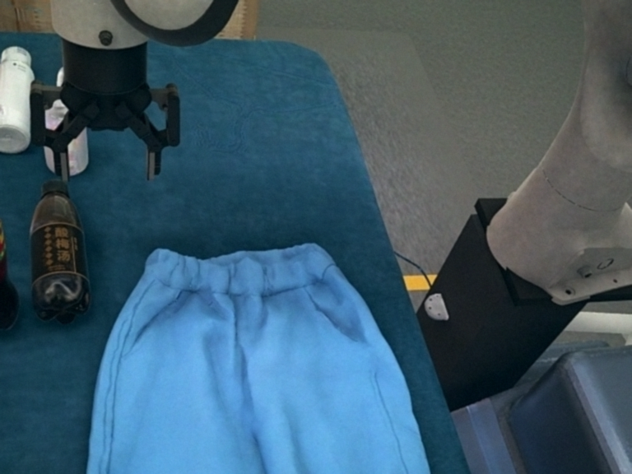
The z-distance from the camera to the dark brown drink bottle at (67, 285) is 729 mm.
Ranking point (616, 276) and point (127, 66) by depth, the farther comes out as point (616, 276).
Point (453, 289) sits 1050 mm from the camera.
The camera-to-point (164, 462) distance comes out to 679 mm.
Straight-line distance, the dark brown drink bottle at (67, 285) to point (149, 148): 167 mm.
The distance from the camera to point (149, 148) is 716 mm.
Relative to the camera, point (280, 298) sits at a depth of 808 mm.
